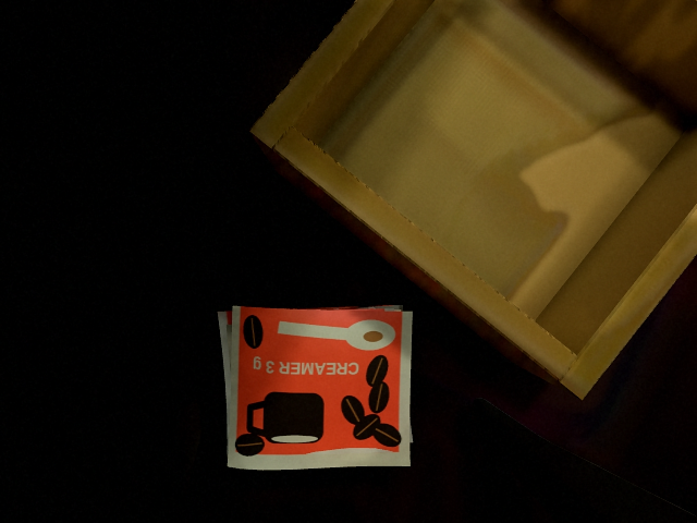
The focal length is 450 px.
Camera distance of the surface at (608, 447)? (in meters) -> about 0.179 meters
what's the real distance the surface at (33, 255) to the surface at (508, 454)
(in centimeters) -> about 18.5 centimeters
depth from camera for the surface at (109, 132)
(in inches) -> about 7.1 inches
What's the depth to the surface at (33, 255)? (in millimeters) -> about 178 millimeters
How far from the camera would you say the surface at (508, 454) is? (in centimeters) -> about 11.6 centimeters
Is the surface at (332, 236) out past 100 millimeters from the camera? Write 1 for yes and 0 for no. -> 1
